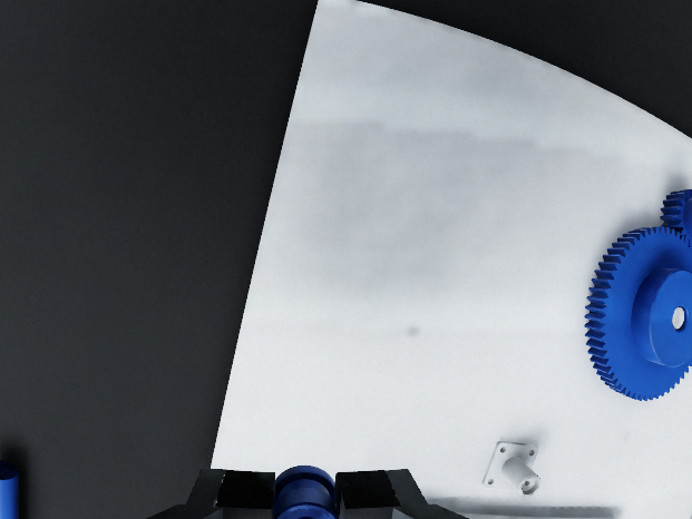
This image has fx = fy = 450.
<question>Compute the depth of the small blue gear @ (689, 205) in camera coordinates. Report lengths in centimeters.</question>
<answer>about 13.4 cm</answer>
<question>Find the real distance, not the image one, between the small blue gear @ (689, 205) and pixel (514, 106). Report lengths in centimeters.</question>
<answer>about 7.8 cm</answer>
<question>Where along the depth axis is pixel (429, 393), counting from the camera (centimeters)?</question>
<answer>about 13.6 cm</answer>
